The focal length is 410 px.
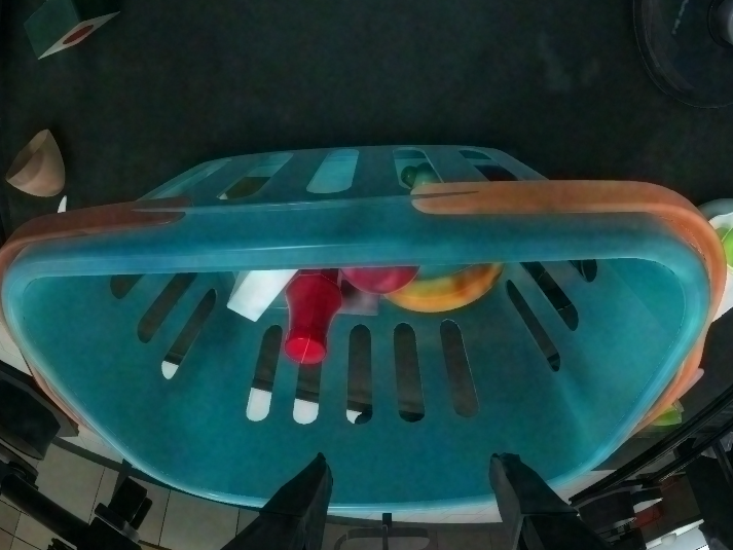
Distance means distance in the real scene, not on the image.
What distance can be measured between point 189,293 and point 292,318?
0.076 metres

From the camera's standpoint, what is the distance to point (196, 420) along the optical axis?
22.1 cm

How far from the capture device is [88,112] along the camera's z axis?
0.612ft

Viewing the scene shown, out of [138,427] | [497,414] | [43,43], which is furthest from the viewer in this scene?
[497,414]

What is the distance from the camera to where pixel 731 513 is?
0.429m

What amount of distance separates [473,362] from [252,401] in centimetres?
176.3

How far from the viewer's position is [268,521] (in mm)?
83

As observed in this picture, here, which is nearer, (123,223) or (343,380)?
(123,223)

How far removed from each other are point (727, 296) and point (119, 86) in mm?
452

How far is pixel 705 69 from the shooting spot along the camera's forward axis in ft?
0.454

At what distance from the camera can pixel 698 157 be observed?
0.188 meters

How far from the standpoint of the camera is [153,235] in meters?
0.085

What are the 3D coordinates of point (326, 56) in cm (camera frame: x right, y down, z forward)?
(-2.1, -10.1, 17.0)

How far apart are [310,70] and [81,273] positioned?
0.138 meters

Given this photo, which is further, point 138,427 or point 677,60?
point 138,427

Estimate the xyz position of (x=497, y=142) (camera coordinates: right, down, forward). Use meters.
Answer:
(0.067, -0.069, 0.196)

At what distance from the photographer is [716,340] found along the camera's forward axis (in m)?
0.314
